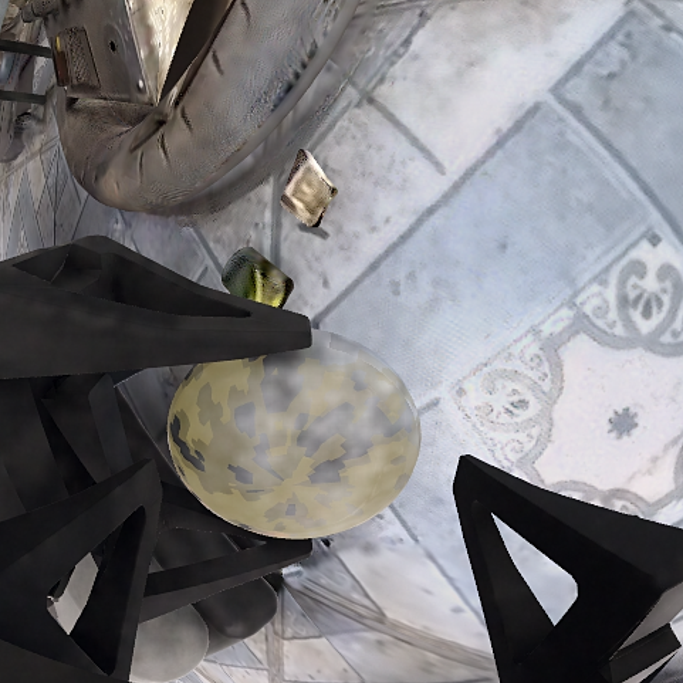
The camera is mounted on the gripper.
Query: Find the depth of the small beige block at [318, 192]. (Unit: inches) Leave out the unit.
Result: 9.8
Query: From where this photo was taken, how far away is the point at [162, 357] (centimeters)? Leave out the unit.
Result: 7.8
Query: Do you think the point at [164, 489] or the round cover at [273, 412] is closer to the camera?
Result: round cover at [273, 412]
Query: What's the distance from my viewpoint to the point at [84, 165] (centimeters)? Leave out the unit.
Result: 29.6
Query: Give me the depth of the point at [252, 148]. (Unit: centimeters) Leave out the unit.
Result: 25.2
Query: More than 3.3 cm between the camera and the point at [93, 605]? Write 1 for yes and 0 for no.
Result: 1
